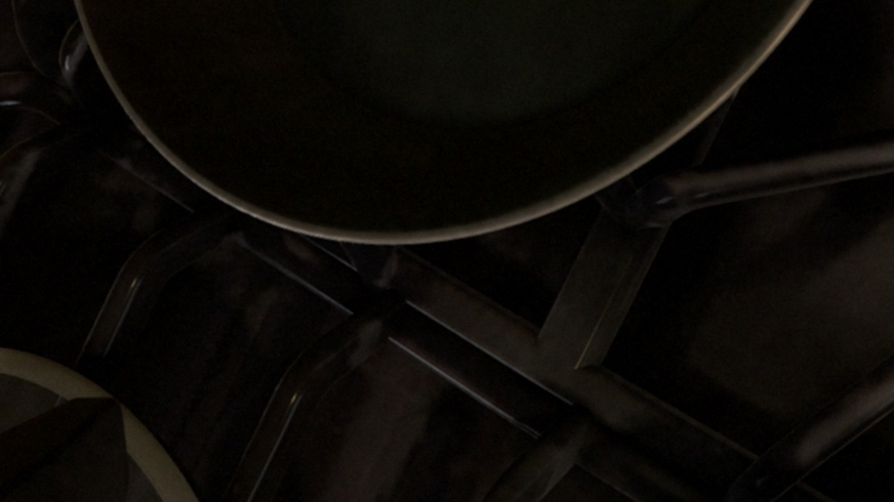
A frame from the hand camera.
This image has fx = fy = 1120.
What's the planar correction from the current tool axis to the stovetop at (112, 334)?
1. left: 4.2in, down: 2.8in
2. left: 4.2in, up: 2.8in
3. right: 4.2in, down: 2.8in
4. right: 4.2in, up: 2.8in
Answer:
1
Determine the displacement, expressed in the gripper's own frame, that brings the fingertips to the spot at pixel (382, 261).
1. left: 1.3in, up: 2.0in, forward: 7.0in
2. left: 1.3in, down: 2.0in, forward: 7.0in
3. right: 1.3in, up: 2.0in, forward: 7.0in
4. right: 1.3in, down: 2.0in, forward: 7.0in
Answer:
2
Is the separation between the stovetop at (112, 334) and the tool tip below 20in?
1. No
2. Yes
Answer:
2
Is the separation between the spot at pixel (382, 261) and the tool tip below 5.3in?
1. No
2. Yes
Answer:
1
